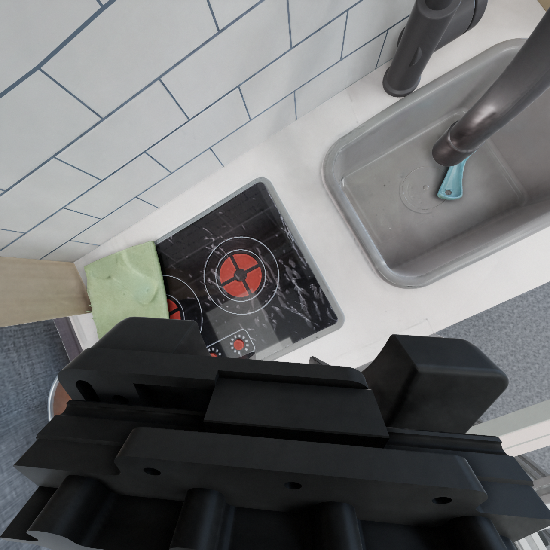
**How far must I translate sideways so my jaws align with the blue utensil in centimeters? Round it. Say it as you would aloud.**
right twenty-one centimetres

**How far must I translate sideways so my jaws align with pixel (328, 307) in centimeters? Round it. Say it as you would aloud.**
right five centimetres

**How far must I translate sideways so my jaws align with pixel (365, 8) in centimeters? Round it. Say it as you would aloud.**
right six centimetres

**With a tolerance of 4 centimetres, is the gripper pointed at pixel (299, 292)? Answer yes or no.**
yes

